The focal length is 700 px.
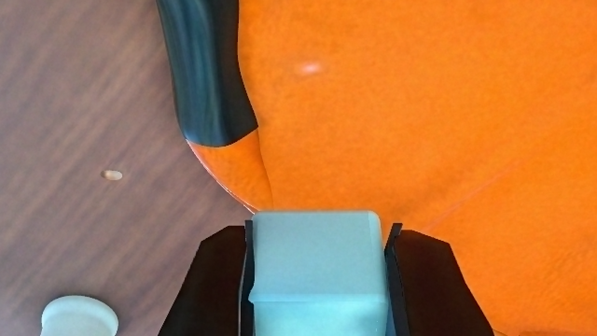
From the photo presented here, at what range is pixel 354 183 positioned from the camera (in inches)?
9.03

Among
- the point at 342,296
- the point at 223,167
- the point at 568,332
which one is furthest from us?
the point at 568,332

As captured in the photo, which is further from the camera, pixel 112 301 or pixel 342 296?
pixel 112 301

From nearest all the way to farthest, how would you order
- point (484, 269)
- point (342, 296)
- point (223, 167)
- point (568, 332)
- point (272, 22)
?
point (342, 296)
point (272, 22)
point (223, 167)
point (484, 269)
point (568, 332)

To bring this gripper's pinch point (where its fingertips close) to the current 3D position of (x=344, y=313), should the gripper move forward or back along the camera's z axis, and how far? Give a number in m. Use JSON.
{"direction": "back", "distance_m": 0.022}

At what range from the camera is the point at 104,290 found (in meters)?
0.265

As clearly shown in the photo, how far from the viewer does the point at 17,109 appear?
21.3 cm

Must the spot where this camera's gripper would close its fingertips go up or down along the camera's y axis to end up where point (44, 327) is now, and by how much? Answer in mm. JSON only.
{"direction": "down", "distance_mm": 40}

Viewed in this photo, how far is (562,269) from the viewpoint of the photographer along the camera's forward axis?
25.7 cm

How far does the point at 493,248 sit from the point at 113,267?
137 mm

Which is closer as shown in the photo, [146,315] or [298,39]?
[298,39]

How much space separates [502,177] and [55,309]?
168 mm

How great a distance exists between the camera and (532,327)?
0.913 feet

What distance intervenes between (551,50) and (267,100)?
0.082 meters

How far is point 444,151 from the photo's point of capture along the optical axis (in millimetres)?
221

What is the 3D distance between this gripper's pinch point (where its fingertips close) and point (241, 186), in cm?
8.3

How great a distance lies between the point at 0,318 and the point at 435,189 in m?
0.174

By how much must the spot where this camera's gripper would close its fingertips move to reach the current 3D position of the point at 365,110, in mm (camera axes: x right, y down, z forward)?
(17, -36, 71)

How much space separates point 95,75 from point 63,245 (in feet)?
0.243

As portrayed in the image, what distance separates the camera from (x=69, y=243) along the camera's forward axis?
24.9 centimetres

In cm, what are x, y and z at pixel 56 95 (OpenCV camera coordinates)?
(-7.2, -2.2, 21.0)

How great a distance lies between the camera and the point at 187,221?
0.799 feet

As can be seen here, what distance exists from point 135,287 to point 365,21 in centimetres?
13.7

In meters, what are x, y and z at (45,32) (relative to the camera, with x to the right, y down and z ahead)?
(-0.071, -0.038, 0.197)

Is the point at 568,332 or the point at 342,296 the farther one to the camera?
the point at 568,332

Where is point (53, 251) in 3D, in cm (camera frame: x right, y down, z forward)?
(-8.7, 3.0, 25.1)

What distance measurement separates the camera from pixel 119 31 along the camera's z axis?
0.197 meters
